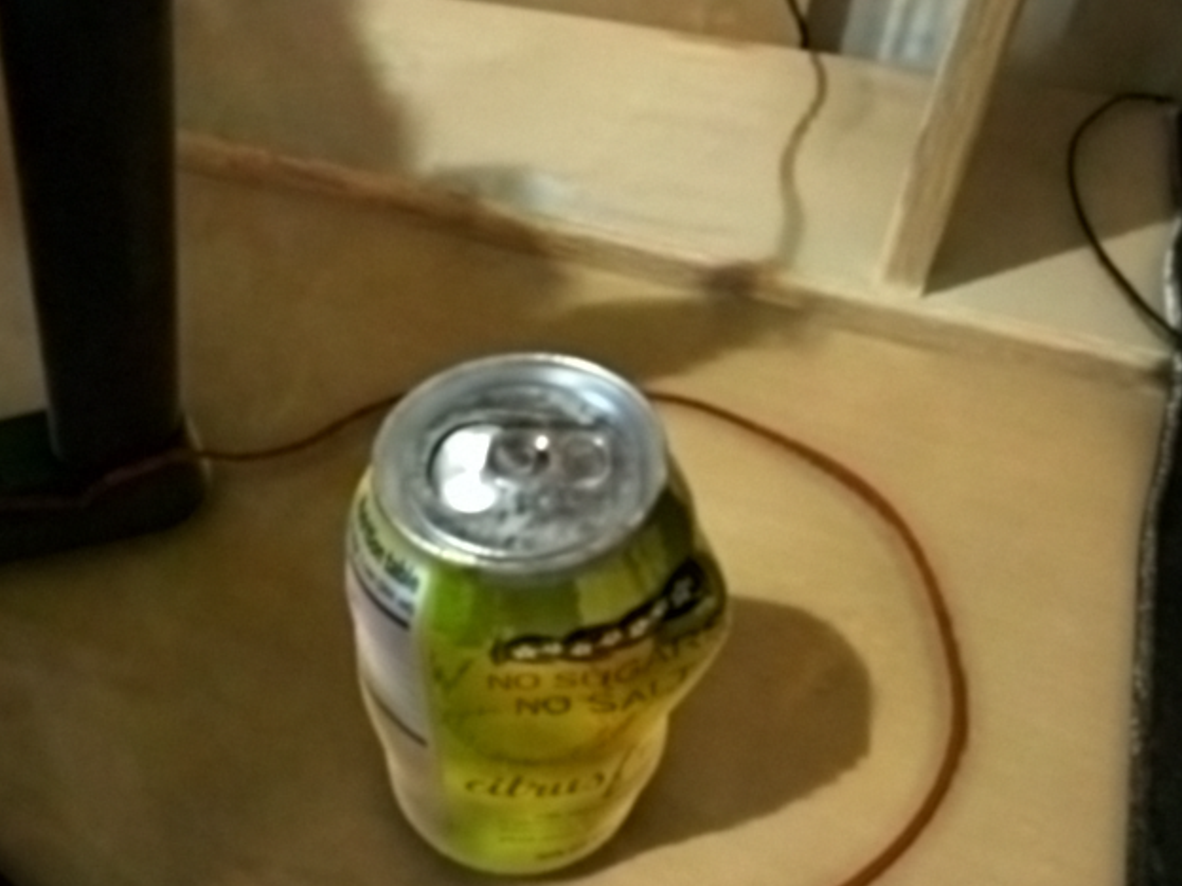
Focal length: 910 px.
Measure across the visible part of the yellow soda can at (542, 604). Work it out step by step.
True size ≈ 7.6 cm
Edges: (358, 665), (713, 549)
Size in the image = √((713 - 358)² + (665 - 549)²) = 373 px
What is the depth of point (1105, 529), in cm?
30.2
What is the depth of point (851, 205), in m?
0.419
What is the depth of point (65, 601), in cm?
28.9
